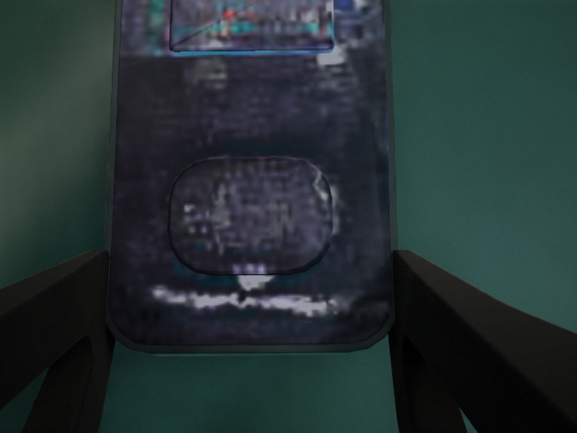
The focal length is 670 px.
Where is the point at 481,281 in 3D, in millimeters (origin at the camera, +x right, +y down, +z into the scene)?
(46, 15, 159)

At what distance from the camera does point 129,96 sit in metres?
0.11

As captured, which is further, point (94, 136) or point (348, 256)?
point (94, 136)

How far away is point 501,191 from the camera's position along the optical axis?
16.5cm

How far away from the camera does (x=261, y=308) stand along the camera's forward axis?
0.340ft

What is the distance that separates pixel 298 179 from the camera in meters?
0.11

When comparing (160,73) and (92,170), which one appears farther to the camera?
(92,170)

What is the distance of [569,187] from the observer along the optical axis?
165mm

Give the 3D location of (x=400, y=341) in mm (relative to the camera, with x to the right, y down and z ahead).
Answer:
(16, 18, 99)

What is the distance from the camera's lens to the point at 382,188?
0.11m

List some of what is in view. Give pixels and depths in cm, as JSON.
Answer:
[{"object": "phone", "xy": [206, 184], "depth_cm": 10.6}]

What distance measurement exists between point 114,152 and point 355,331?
1.92 inches

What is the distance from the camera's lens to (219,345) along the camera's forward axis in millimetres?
102

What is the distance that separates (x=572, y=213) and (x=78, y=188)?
0.411 ft

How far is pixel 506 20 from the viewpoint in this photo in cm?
17.8

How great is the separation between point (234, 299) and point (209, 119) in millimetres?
30

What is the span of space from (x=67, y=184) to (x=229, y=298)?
9.1 cm

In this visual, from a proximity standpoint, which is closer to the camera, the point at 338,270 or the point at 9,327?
the point at 9,327
